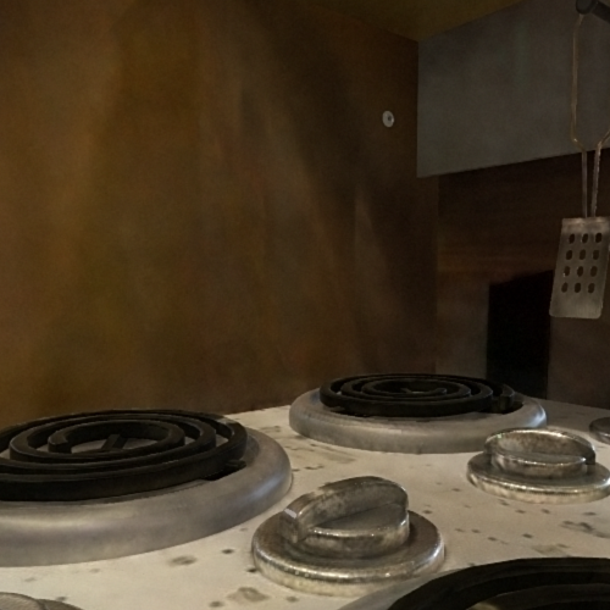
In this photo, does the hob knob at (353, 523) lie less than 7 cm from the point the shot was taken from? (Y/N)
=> N.
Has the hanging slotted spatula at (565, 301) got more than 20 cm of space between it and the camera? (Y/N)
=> Y.
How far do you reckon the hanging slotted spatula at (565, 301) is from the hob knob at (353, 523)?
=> About 19.4 cm.
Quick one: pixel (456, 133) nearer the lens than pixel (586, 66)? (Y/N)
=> N.
